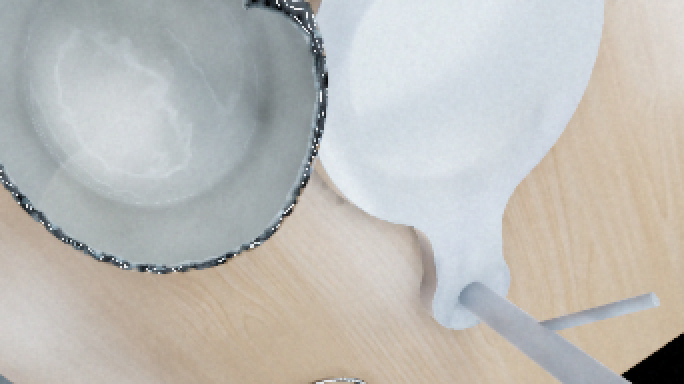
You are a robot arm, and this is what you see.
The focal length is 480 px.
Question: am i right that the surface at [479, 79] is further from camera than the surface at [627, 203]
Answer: no

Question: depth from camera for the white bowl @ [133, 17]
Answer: ~212 millimeters

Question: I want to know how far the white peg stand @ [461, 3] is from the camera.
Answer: ~280 millimeters

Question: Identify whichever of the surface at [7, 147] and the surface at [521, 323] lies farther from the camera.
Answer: the surface at [521, 323]

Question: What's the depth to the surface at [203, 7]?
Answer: ~220 millimeters

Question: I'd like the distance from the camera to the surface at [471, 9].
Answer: ~284 millimeters

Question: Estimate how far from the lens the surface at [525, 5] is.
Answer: ~297 millimeters

